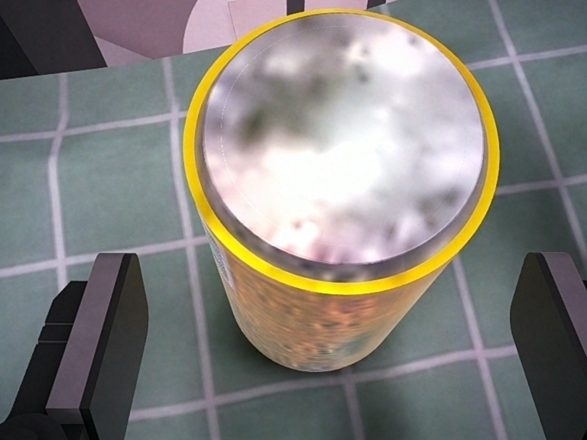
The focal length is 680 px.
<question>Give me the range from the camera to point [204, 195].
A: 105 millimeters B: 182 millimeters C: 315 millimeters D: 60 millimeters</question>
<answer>A</answer>
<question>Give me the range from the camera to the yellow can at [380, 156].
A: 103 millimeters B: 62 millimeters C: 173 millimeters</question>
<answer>A</answer>
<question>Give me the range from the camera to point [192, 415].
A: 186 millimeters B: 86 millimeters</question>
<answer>A</answer>
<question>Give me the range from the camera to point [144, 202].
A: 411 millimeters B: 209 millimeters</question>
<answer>B</answer>
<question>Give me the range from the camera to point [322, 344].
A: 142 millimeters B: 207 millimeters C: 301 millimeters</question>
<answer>A</answer>
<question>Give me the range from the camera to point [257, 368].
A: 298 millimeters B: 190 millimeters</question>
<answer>B</answer>
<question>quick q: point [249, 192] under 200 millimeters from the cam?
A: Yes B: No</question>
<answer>A</answer>
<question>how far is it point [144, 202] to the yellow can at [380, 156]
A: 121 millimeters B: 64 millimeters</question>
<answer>A</answer>
